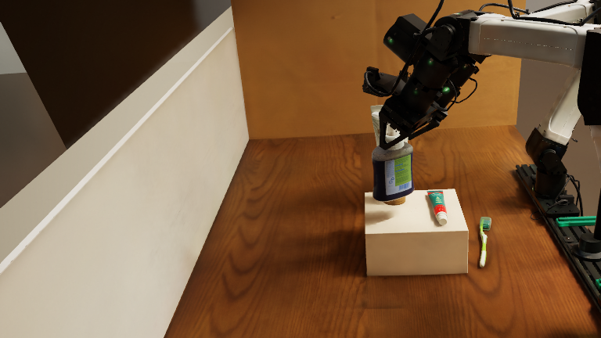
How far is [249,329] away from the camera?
1105mm

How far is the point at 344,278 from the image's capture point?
122.9 cm

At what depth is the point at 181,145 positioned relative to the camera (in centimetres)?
128.8

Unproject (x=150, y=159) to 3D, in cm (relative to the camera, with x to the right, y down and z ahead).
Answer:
(-25.9, -1.7, 110.1)

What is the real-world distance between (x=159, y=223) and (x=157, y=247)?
4.4 centimetres

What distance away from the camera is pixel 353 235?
4.547ft

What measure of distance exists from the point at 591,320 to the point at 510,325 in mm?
131

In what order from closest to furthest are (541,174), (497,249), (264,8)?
1. (497,249)
2. (541,174)
3. (264,8)

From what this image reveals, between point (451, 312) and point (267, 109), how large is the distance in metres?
1.054

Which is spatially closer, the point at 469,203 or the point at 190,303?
the point at 190,303

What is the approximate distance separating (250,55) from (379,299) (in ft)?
3.316

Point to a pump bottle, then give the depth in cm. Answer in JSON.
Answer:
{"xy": [389, 173], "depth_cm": 118.0}

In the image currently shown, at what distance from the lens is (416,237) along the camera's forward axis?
118.9cm

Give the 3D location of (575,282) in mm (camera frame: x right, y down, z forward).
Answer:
(497, 206, 1153)

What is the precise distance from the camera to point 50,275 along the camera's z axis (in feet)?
2.410

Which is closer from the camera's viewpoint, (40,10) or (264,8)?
(40,10)

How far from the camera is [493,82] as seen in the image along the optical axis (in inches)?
75.13

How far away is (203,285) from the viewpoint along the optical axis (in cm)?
124.9
